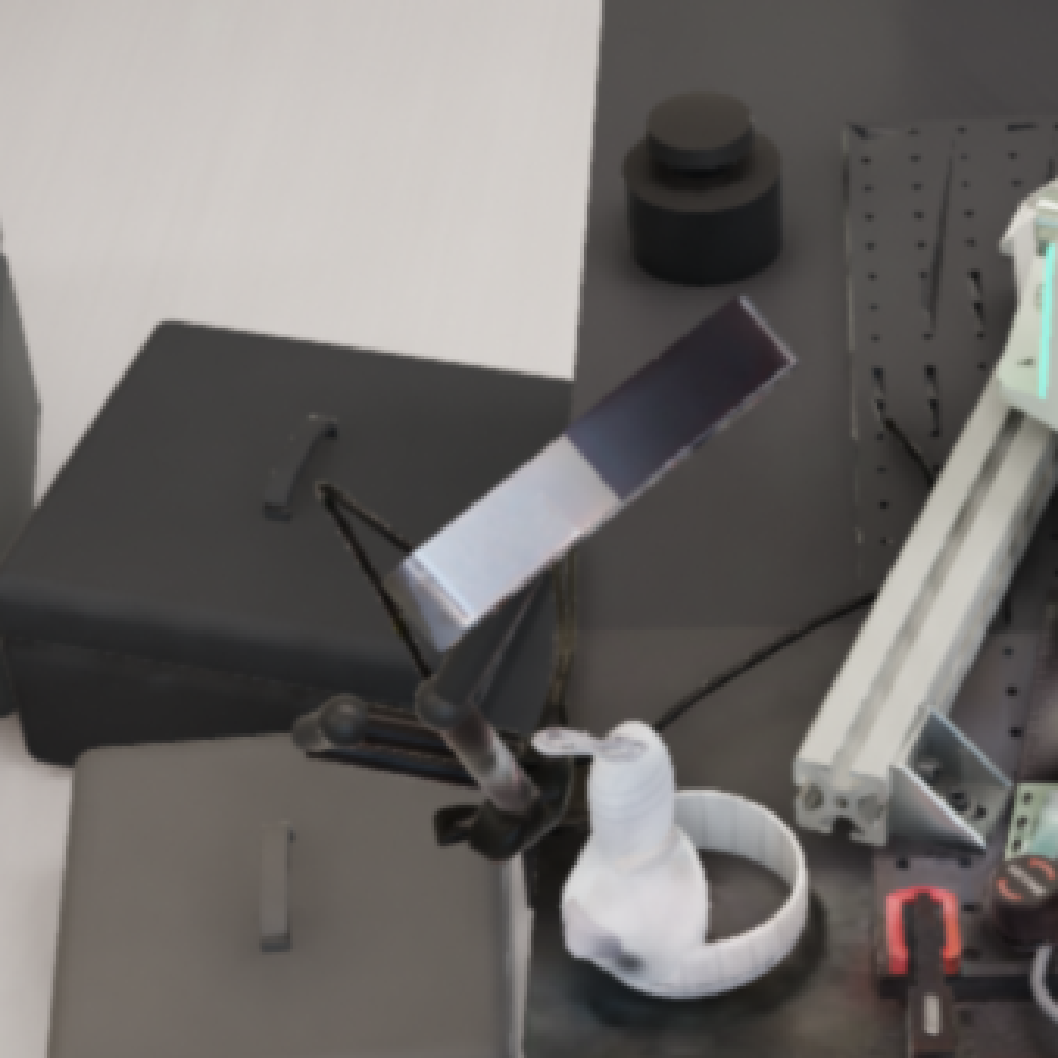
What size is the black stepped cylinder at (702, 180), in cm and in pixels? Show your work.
Physical size: about 9.7 cm
Opposite edges: (702, 91), (702, 286)
Size in pixels = 286 - 91 = 195 px
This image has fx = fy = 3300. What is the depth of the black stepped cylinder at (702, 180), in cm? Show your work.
Depth = focal length * physical size / size in pixels = 3300 * 9.7 / 195 = 164.2 cm
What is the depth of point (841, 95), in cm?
177.8
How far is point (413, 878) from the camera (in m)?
2.22
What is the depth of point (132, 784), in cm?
229.3
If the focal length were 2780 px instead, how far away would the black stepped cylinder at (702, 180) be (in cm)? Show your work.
Depth = focal length * physical size / size in pixels = 2780 * 9.7 / 195 = 138.3 cm
